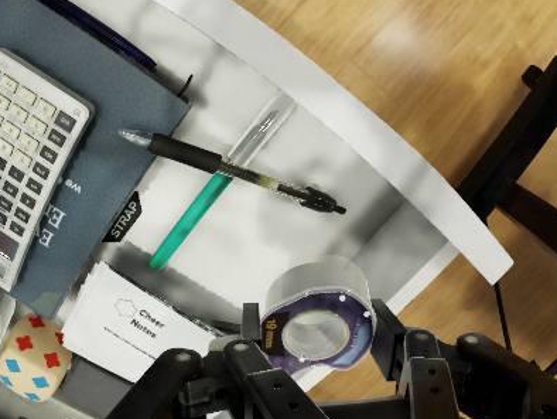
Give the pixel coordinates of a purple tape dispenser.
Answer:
[286, 296]

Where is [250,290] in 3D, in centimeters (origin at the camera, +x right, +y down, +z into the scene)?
(-1.9, 5.8, 26.3)

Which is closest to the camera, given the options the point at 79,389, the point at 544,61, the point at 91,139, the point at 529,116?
the point at 91,139

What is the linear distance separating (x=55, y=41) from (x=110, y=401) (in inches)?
10.35

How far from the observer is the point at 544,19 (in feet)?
2.13

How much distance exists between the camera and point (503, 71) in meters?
0.70

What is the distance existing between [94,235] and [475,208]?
668 millimetres

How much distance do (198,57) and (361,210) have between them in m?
0.14

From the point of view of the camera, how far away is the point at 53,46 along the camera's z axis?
158mm

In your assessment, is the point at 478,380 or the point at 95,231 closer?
the point at 478,380

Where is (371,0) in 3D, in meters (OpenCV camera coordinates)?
(0.177, -0.397, 0.631)

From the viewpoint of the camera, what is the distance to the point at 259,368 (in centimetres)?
10.3

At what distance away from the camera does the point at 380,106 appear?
718 mm

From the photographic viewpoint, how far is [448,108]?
2.387 ft

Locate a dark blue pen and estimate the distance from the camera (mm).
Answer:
(84, 19), 172 mm

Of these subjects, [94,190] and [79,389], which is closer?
[94,190]

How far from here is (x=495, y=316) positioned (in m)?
0.99

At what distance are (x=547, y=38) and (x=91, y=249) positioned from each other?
975mm

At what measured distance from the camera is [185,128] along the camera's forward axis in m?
0.21
